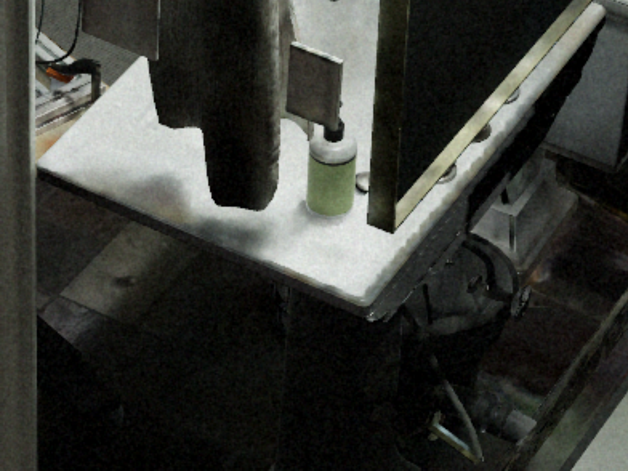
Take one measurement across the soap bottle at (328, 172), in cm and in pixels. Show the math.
True span ~ 6.6 cm
Opposite edges: (307, 172), (355, 174)
Span in pixels = sqrt((355 - 307)**2 + (174 - 172)**2) = 48 px
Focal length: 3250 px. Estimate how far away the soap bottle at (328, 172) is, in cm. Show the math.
Distance = focal length * true span / span in pixels = 3250 * 6.6 / 48 = 446.9 cm
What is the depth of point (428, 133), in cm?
442.0
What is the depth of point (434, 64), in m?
4.347
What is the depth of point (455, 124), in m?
4.507
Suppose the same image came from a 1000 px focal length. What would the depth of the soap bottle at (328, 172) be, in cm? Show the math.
Distance = focal length * true span / span in pixels = 1000 * 6.6 / 48 = 137.5 cm
